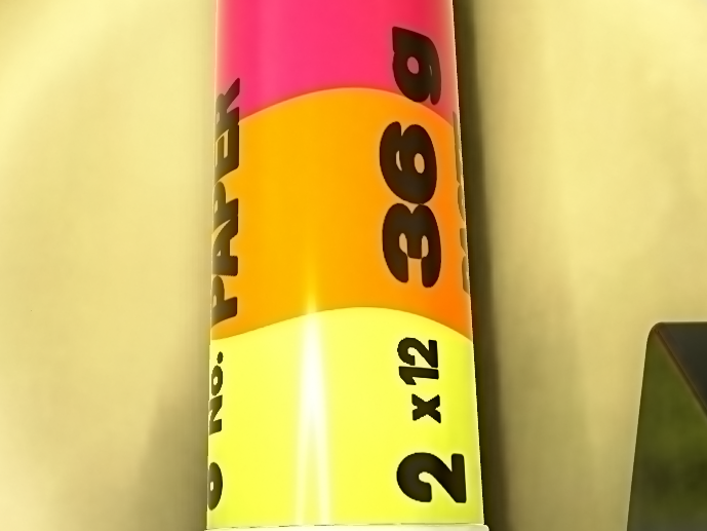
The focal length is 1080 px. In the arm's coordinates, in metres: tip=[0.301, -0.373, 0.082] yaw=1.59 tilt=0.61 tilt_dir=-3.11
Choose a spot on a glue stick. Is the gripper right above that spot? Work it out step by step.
Glue stick: at (316, 205)
Going straight down, the gripper lands at: (302, 429)
Offset right in the picture ≈ 0.000 m
Offset up in the picture ≈ 0.022 m
Picture right, in the arm's axes = (cos(yaw), sin(yaw)) = (cos(1.59), sin(1.59)) = (-0.019, 1.000)
Picture up, in the arm's axes = (-sin(yaw), cos(yaw)) = (-1.000, -0.019)
Move = offset right × picture right + offset up × picture up = 0.000 × (-0.019, 1.000) + 0.022 × (-1.000, -0.019) = (-0.022, 0.000) m
Target = tip + move = (0.301, -0.373) + (-0.022, 0.000) = (0.279, -0.373) m
Length of the move = √((-0.022)² + 0.000²) = 0.022 m
Lined up (within 0.02 m)? 0.022 ≥ 0.02, so no
